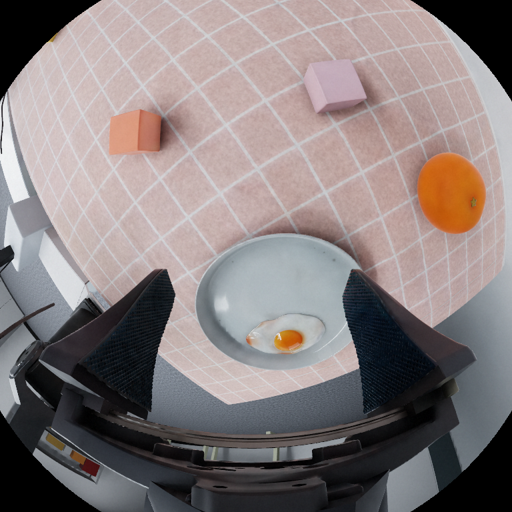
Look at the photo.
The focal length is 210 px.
**Question:** Range to the orange block at (139, 128) in millimetres? Number only.
**Answer:** 119

**Question:** Range to the pink block at (335, 85) in millimetres? Number only.
**Answer:** 99

**Question:** Range to the grey plate at (297, 262) in millimetres? Number only.
**Answer:** 190

**Question:** Range to the orange fruit at (447, 192) in millimetres? Number only.
**Answer:** 107

**Question:** Range to the spot at (485, 256) in millimetres? Number only.
**Answer:** 166

**Question:** Range to the spot at (252, 229) in millimetres? Number only.
**Answer:** 184

**Question:** If I'm looking through this camera, how far away is the spot at (101, 108) in millimetres? Number only.
**Answer:** 135

**Question:** aim check on the spot at (252, 229), tolerance 33 millimetres
(Y/N)
**Answer:** Y

